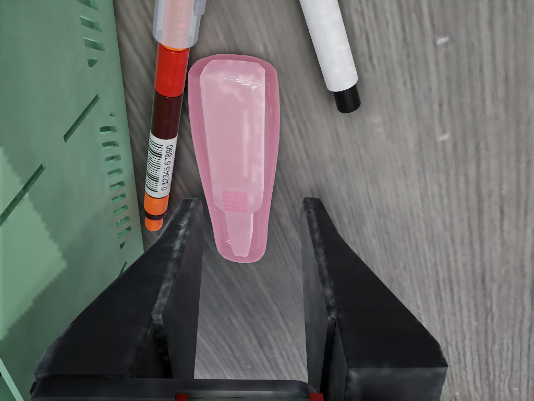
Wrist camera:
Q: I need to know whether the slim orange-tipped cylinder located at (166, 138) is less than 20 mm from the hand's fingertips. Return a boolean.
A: False
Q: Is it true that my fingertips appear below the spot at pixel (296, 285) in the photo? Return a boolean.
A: False.
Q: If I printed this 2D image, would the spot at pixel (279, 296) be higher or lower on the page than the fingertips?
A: Lower.
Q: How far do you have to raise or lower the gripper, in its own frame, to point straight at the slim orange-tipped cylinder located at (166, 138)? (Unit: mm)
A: 33 mm up.
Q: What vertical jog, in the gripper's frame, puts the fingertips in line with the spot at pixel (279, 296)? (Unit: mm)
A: 60 mm down.
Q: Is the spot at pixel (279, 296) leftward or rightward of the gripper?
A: Right.
